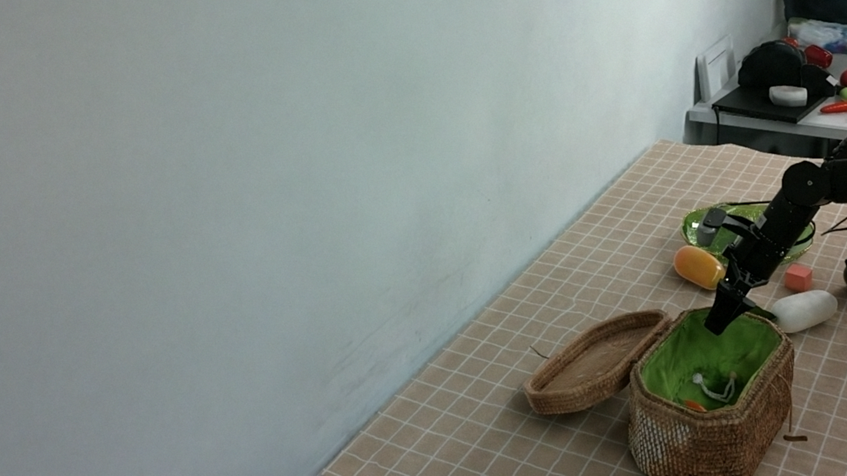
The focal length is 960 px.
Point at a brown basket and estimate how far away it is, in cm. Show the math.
Pixel: (752, 354)
Edges: (524, 390), (791, 390)
Size in pixels = 791 - 524 = 267 px
Actual size ~ 36.7 cm
Depth = focal length * actual size / size in pixels = 960 * 36.7 / 267 = 132.0 cm
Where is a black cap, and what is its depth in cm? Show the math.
Pixel: (776, 66)
Edges: (743, 59), (830, 73)
Size in pixels = sqrt((830 - 743)**2 + (73 - 59)**2) = 88 px
Actual size ~ 23.7 cm
Depth = focal length * actual size / size in pixels = 960 * 23.7 / 88 = 258.5 cm
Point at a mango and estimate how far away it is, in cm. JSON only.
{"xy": [693, 263], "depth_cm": 172.0}
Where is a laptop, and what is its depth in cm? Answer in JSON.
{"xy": [738, 99], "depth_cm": 264.2}
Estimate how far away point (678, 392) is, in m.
1.411
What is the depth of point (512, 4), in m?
1.705
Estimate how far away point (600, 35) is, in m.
2.072
